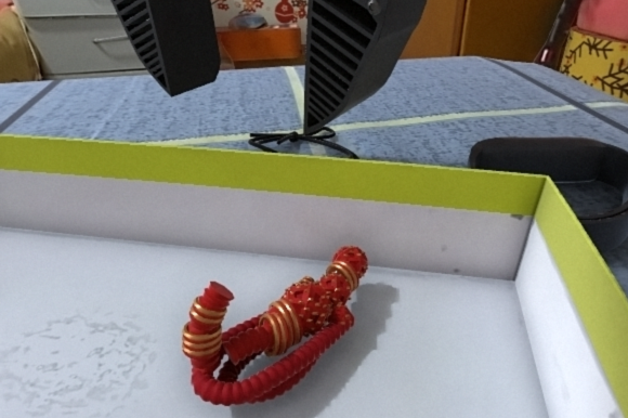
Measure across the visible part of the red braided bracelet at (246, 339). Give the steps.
Physical size ≈ 3.8 cm
Endpoints: (186, 355), (350, 312)
Size in the image = √((350 − 186)² + (355 − 312)²) = 170 px
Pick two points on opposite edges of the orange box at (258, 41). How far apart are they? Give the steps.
Physical size ≈ 14.7 cm
Endpoints: (257, 13), (259, 59)
Size in the image = √((259 − 257)² + (59 − 13)²) = 46 px
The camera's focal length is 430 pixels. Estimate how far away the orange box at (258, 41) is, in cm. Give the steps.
Depth = focal length × physical size / size in the image = 430 × 14.7 / 46 = 137.4 cm
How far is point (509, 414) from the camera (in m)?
0.093
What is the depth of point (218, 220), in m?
0.137
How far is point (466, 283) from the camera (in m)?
0.128
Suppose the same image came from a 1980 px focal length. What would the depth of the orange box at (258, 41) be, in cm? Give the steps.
Depth = focal length × physical size / size in the image = 1980 × 14.7 / 46 = 632.7 cm
